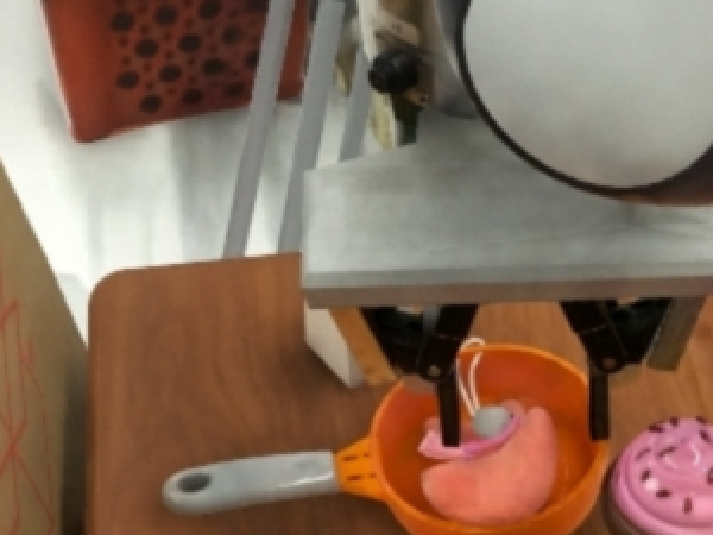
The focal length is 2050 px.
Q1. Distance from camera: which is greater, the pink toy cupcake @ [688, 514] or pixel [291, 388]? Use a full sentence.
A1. Between the pink toy cupcake @ [688, 514] and pixel [291, 388], the more distant from the lens is pixel [291, 388].

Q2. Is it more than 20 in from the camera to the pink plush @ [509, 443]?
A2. Yes.

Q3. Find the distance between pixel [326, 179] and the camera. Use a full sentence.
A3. Looking through the camera, pixel [326, 179] is about 22.8 in away.

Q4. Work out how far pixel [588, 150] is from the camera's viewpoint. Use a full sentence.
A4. The distance from the camera to pixel [588, 150] is 18.0 in.

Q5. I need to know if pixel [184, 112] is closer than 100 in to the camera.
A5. Yes.

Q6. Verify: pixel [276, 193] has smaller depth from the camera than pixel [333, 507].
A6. No.

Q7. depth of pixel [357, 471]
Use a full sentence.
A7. The image puts pixel [357, 471] at a depth of 29.8 in.

